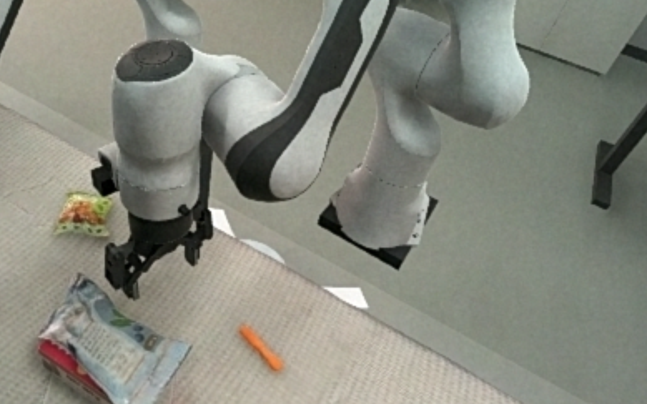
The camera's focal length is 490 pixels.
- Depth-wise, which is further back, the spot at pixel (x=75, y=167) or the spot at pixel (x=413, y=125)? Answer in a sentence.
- The spot at pixel (x=75, y=167) is the farther one.
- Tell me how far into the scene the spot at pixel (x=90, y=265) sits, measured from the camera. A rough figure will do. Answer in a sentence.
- It's 0.76 meters away.
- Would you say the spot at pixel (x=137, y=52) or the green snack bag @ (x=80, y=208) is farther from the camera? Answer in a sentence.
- I think the green snack bag @ (x=80, y=208).
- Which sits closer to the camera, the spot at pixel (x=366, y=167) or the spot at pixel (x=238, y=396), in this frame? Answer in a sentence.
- The spot at pixel (x=238, y=396) is in front.
